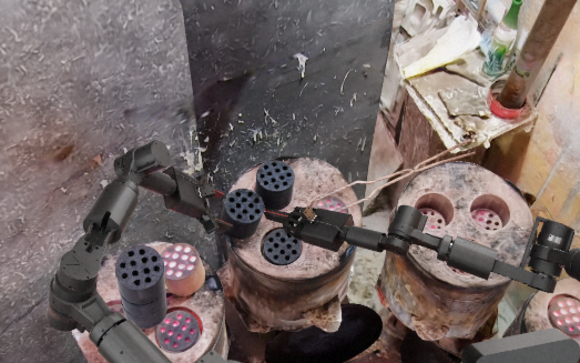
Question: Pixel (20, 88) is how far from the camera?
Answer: 4.5 feet.

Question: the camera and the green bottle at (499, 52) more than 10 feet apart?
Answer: No.

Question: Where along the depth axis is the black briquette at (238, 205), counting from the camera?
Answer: 5.7 feet.

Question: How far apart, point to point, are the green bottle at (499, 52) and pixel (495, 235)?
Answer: 1.8 feet.

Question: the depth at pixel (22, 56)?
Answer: 4.4 feet.

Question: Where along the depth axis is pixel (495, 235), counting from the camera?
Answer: 6.0 feet.

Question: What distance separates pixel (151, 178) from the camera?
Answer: 4.8 feet.

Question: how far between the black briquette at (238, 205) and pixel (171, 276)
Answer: 0.8 feet.

